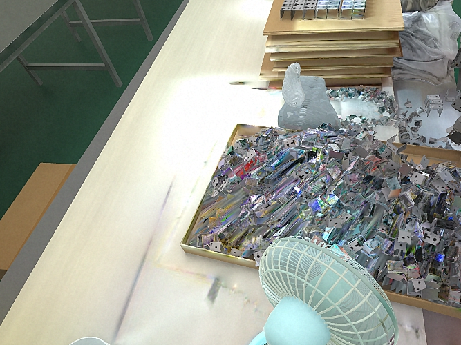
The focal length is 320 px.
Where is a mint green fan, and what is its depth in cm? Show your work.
Position in the image: (321, 319)
Edges: (269, 316), (398, 339)
Span in pixels = sqrt((398 - 269)**2 + (339 - 316)**2) = 131 px
Real span ~ 17.6 cm
Distance from the camera = focal length * real span / span in pixels = 320 * 17.6 / 131 = 43.0 cm
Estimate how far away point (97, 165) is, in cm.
102.4
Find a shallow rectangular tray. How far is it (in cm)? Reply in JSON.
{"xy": [213, 254], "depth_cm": 75.1}
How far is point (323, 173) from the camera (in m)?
0.729
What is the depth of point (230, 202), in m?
0.804
